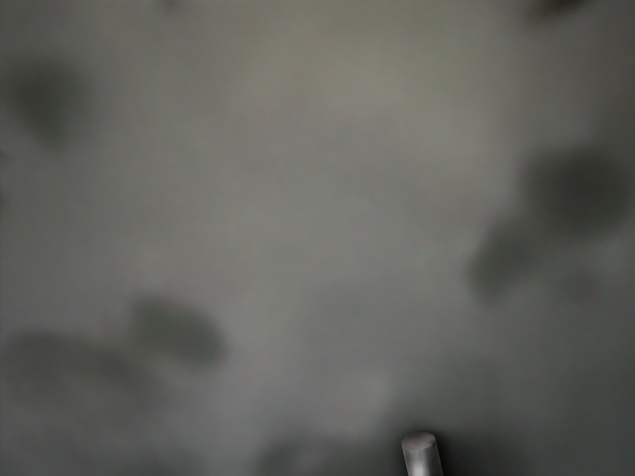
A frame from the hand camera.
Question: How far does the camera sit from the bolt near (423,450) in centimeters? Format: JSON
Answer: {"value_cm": 10.7}

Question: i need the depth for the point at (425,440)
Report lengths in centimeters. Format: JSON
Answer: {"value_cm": 10.9}

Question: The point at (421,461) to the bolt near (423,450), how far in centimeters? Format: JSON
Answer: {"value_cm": 0.2}

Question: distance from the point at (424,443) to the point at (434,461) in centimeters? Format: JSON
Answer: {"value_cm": 0.3}

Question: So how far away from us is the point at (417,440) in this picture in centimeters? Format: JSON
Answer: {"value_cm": 10.9}

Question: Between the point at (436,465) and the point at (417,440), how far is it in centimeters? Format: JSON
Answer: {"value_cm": 0.5}

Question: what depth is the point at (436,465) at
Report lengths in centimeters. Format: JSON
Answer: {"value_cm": 10.8}

